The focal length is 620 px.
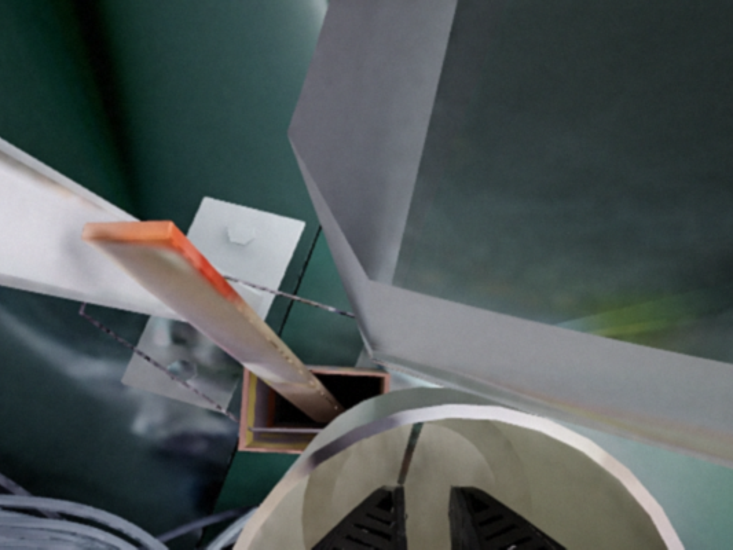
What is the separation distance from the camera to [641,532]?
0.101m

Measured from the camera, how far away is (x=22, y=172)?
13.6 cm

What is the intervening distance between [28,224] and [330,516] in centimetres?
11.6

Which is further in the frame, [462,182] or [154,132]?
[154,132]

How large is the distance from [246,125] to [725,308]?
0.388m

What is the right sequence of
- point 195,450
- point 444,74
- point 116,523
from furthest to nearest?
1. point 195,450
2. point 116,523
3. point 444,74

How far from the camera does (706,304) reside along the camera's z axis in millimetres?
120

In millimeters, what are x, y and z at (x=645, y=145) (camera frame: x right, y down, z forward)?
(31, -15, 70)

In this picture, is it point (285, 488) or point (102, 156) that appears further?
point (102, 156)

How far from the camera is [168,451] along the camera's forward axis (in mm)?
423

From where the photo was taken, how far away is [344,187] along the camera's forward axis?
0.031 m

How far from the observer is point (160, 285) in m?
0.185

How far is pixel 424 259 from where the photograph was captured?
17.7 centimetres

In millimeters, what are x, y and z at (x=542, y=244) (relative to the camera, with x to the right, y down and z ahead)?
(34, -6, 122)

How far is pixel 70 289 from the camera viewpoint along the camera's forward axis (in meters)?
0.175

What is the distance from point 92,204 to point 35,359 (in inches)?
12.38

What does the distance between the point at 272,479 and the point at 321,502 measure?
25.0 cm
